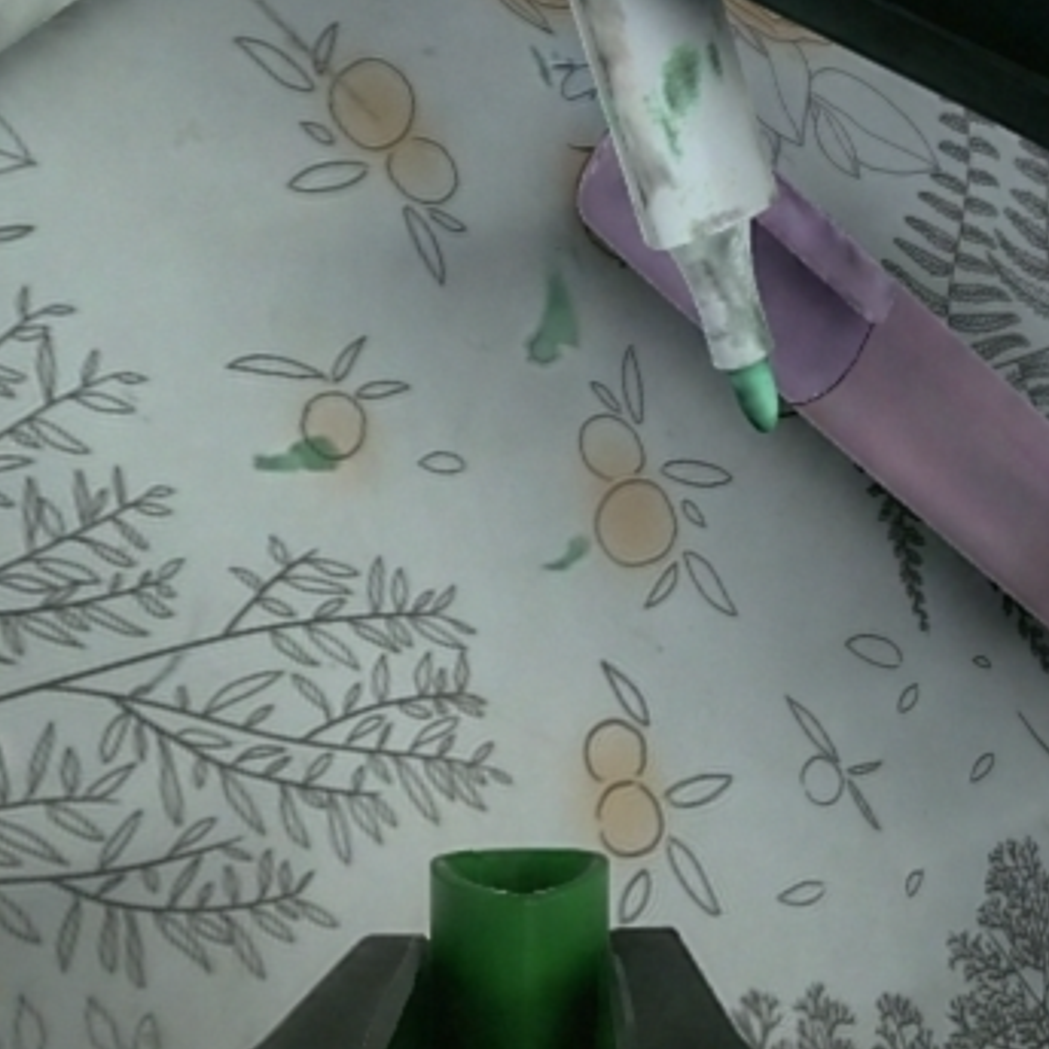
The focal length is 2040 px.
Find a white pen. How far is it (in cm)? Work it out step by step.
Position in the image: (641, 68)
Edge pixels: (625, 175), (759, 132)
Size in the image = sqrt((759 - 625)**2 + (175 - 132)**2) = 141 px
Physical size ~ 1.2 cm
Distance from the camera = focal length * physical size / size in the image = 2040 * 1.2 / 141 = 17.4 cm
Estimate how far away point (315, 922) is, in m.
0.215
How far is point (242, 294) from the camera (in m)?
0.230
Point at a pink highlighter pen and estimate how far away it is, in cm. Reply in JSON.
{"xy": [1026, 477], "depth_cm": 27.7}
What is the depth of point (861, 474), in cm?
28.0
